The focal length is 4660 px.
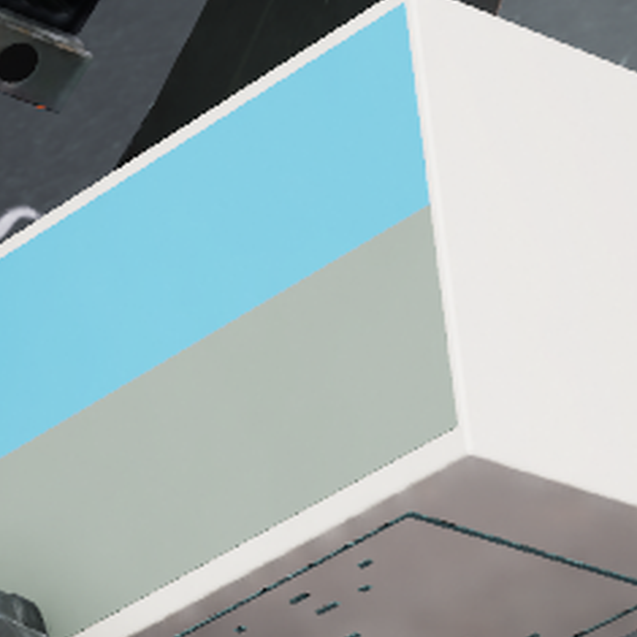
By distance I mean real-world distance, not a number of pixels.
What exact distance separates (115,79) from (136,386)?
360mm

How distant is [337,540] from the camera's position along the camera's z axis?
0.435 metres

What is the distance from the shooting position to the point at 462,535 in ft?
1.434

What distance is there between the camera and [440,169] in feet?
1.426

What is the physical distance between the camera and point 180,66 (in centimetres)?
57.6

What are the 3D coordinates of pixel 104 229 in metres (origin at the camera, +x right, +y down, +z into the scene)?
(-0.022, -0.009, 0.469)

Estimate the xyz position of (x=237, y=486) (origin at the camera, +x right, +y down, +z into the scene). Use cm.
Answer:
(-0.8, 1.6, 44.4)

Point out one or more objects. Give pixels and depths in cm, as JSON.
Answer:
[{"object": "white box", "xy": [351, 538], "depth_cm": 43.5}]

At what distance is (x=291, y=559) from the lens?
43.8 cm

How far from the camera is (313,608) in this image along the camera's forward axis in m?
0.449

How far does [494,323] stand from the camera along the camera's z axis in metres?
0.431

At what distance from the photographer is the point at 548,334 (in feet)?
1.431
